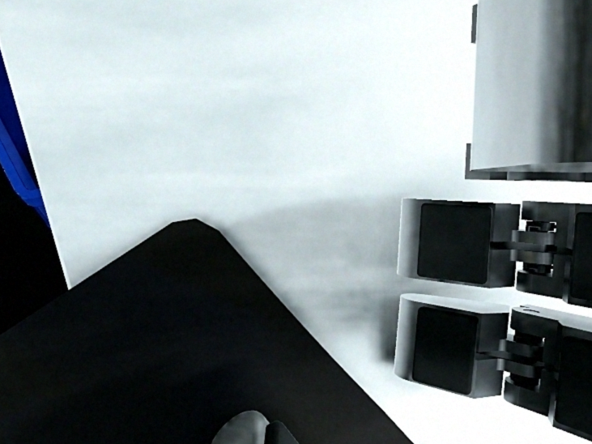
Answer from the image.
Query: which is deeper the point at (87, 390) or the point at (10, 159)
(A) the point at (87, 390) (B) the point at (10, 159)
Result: (B) the point at (10, 159)
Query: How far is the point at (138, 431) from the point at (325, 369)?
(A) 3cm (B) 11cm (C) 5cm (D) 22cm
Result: (C) 5cm
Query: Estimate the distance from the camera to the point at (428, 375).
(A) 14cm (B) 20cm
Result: (A) 14cm
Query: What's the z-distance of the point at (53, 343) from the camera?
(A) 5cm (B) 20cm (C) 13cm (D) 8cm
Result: (C) 13cm
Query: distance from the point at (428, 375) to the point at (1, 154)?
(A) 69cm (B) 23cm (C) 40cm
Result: (A) 69cm
